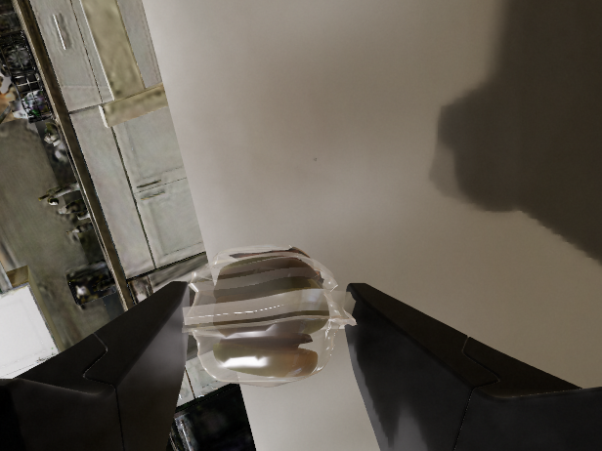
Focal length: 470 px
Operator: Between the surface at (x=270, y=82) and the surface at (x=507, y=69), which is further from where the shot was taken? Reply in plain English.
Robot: As for the surface at (x=507, y=69) and the surface at (x=270, y=82), the farther away is the surface at (x=270, y=82).
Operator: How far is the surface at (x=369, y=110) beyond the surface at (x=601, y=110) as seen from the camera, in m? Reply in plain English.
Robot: How much farther the surface at (x=369, y=110) is than the surface at (x=601, y=110) from the camera: 0.072 meters.
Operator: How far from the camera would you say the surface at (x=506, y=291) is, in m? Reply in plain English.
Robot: The distance between the camera and the surface at (x=506, y=291) comes out to 0.162 meters.
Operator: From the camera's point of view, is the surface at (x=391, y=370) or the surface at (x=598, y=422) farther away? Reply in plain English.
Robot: Between the surface at (x=598, y=422) and the surface at (x=391, y=370), the more distant from the lens is the surface at (x=391, y=370).
